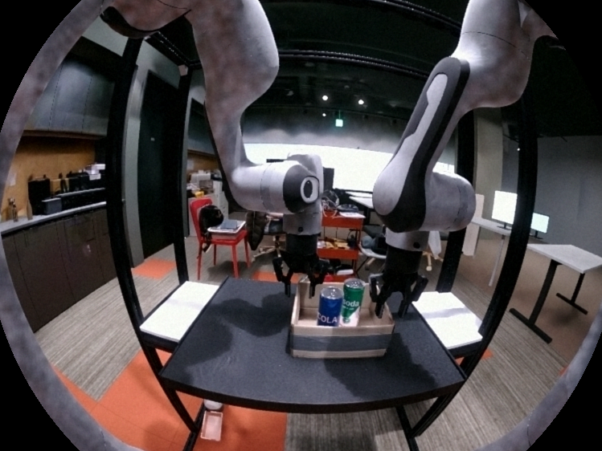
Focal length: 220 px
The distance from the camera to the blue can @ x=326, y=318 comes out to 43.7 cm.
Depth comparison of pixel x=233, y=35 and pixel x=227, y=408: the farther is pixel x=227, y=408.
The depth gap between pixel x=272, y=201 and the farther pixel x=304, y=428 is 33.4 cm.
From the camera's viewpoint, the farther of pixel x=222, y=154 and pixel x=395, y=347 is pixel x=395, y=347.
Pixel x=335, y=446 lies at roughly 59.7 cm from the camera.
